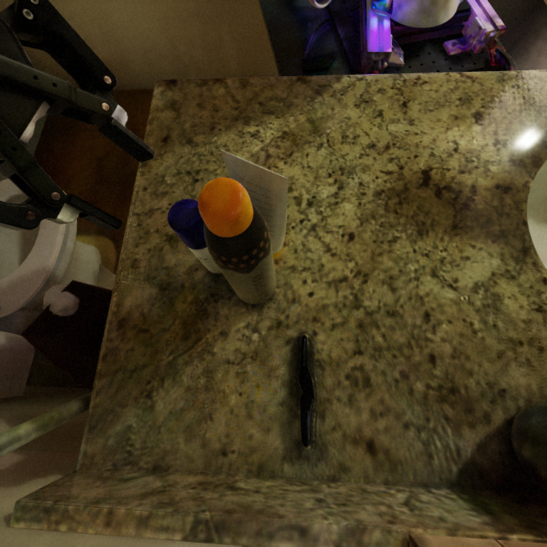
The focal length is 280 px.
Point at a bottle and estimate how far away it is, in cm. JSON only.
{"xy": [236, 223], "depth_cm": 17.5}
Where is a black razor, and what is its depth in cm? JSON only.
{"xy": [305, 397], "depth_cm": 30.1}
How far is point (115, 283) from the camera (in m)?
0.36
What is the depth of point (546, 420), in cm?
24.7
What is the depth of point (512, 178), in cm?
37.7
